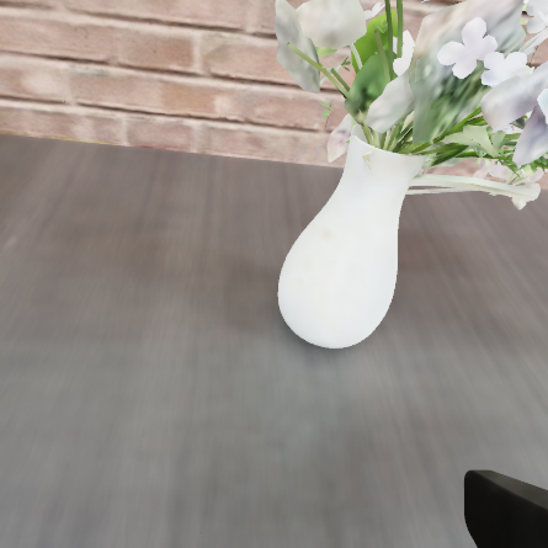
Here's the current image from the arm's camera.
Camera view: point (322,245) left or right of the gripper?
right
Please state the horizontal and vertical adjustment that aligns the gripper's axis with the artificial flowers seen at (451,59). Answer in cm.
right 10.6 cm and up 13.8 cm
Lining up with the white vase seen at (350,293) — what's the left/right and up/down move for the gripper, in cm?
right 10.1 cm and up 1.5 cm
